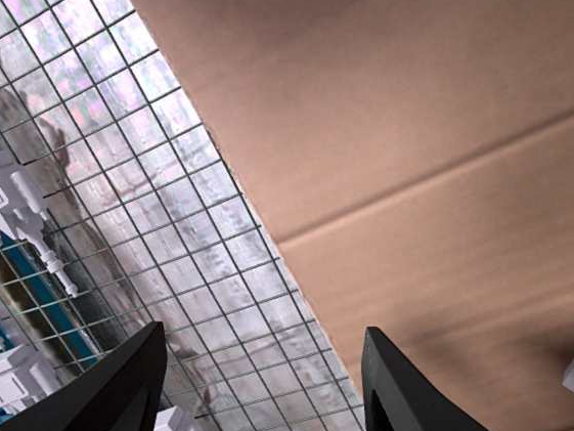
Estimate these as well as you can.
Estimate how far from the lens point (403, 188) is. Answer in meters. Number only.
0.164
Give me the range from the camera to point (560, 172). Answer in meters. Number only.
0.151
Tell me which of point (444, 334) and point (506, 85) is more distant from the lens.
point (444, 334)
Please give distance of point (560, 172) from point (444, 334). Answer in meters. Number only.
0.075
